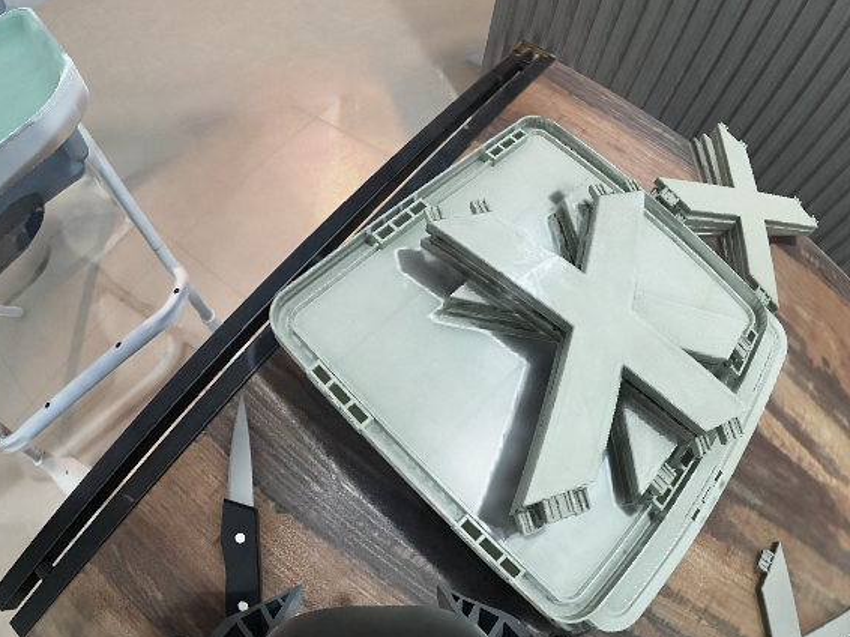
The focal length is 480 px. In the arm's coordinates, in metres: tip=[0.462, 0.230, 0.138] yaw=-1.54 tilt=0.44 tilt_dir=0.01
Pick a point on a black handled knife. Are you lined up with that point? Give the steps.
Black handled knife: pixel (247, 583)
Where the gripper would land: (368, 565)
Offset right in the image ≈ -0.068 m
Offset up in the image ≈ -0.014 m
Image right, in the arm's axes = (cos(yaw), sin(yaw)) = (cos(-1.54), sin(-1.54)) = (0.031, -1.000)
Image up, in the arm's axes = (-sin(yaw), cos(yaw)) = (1.000, 0.031)
Move = offset right × image right + offset up × image up = -0.068 × (0.031, -1.000) + (-0.014) × (1.000, 0.031) = (-0.016, 0.068) m
Target = tip + move = (0.462, 0.230) + (-0.016, 0.068) = (0.446, 0.298) m
Length of the move = √((-0.016)² + 0.068²) = 0.070 m
Lined up (within 0.02 m)? 0.070 ≥ 0.02, so no
